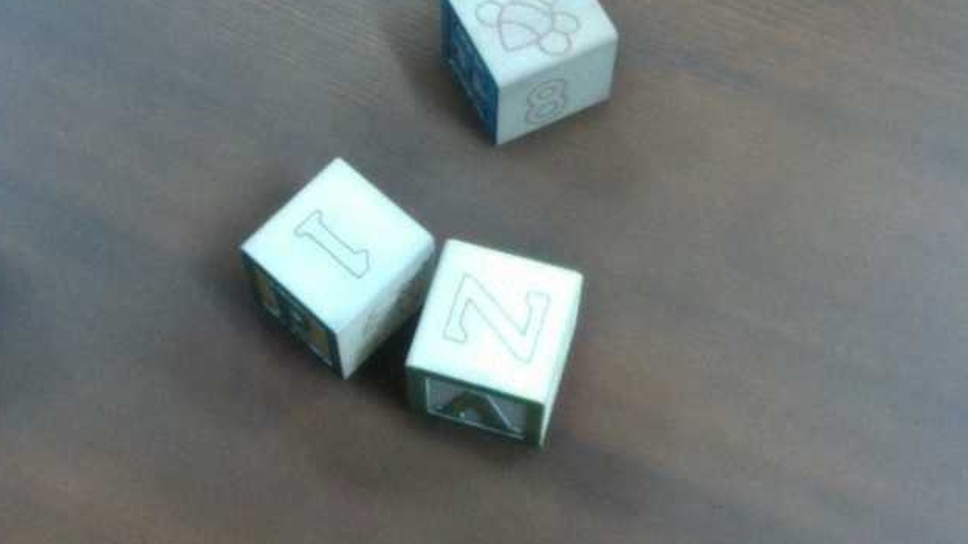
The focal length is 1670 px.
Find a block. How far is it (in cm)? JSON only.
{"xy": [468, 335], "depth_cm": 34.4}
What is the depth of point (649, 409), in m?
0.365
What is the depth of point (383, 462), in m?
0.364
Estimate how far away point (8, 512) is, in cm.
36.4
